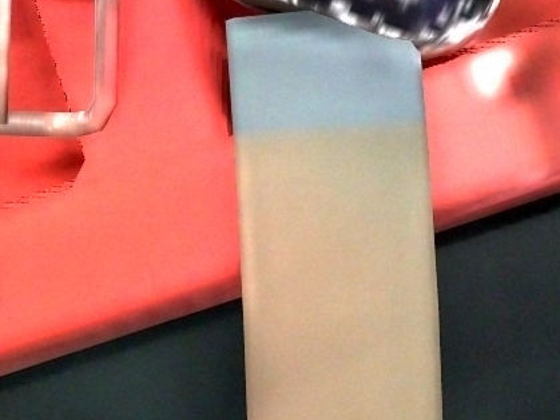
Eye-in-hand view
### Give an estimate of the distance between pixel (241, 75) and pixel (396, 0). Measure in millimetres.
about 18 mm

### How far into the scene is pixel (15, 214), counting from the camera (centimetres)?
about 10.6 cm

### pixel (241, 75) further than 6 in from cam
no

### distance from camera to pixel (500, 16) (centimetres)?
about 11.6 cm

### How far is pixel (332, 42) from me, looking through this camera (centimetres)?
about 10.3 cm

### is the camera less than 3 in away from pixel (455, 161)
no

